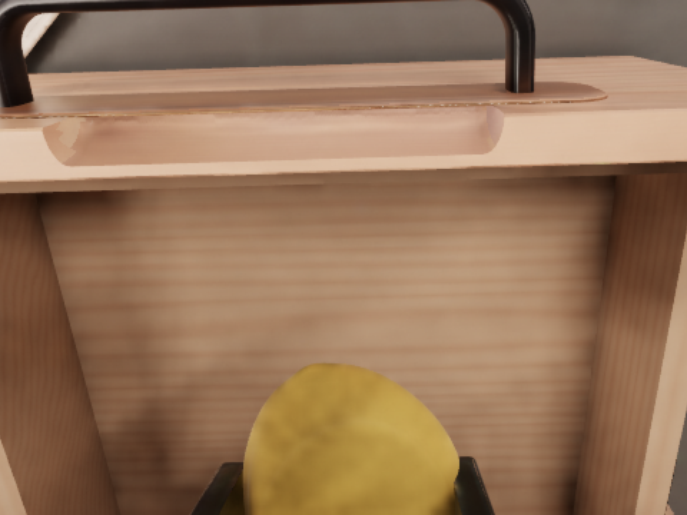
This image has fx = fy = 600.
Prompt: Based on this photo, what's the distance between point 288,341 and point 631,461 (centimeters)? Roughly is fine.
Response: 17

Prompt: dist point 337,66 to point 521,485 (centimeters)? Roughly is fine.
Response: 25

Prompt: Which object has the greater depth, point 337,66 or point 521,485?
Response: point 521,485

Prompt: I'm checking: point 288,341 further than 60 cm from the camera?
Response: no

Prompt: Depth estimate for point 245,301, please. [centimeters] Roughly is fine.
Response: 29

Prompt: how far apart point 162,258 and point 543,249
[centimeters] Roughly is fine.
Response: 18

Prompt: What is the distance between the camera and point 162,258 (centimeters)? Roughly is fine.
Response: 29

